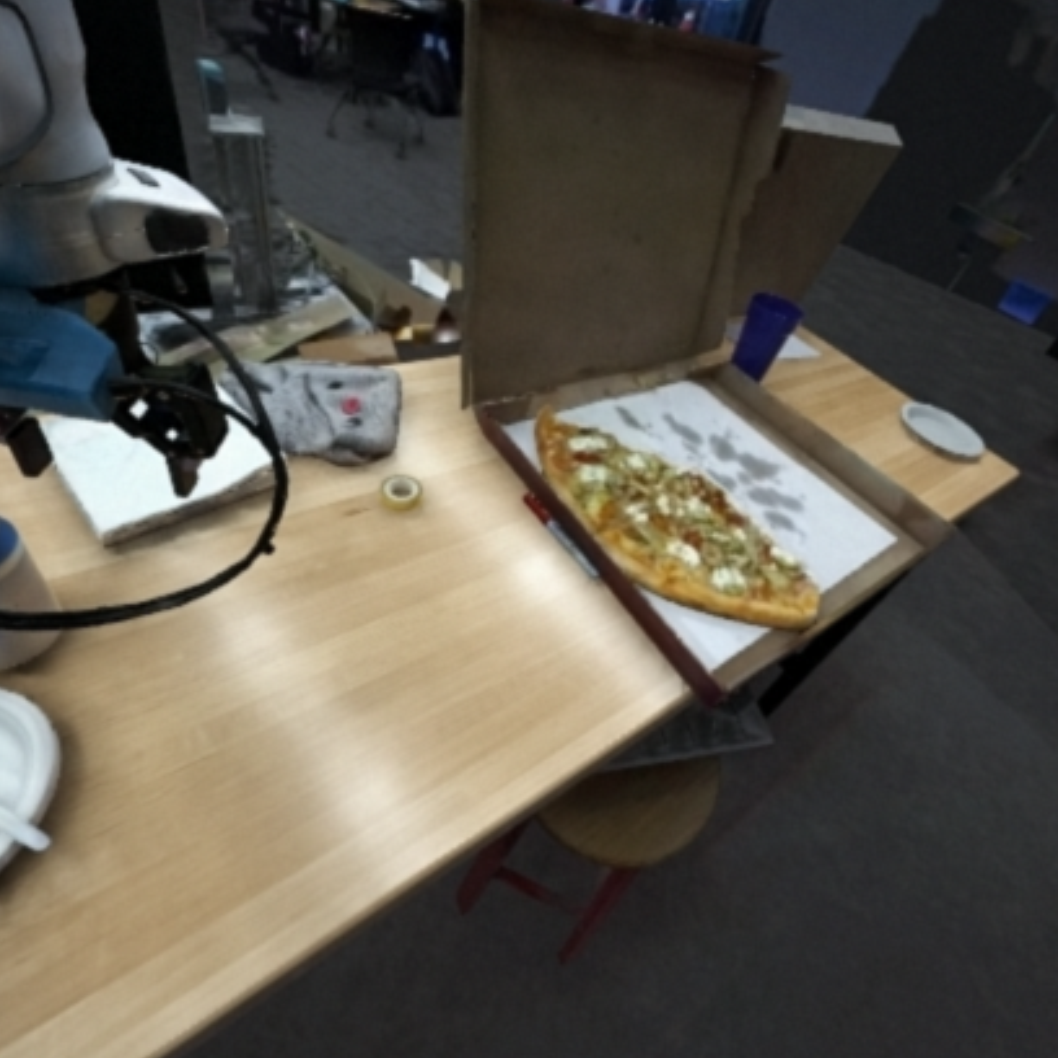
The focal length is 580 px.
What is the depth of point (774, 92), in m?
0.810
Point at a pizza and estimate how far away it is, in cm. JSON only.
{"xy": [639, 488], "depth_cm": 73.9}
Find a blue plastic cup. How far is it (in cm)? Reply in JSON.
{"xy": [763, 325], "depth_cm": 94.3}
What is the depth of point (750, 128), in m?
0.845
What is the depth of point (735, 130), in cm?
84.6
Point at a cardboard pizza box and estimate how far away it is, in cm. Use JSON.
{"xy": [592, 302], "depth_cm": 82.7}
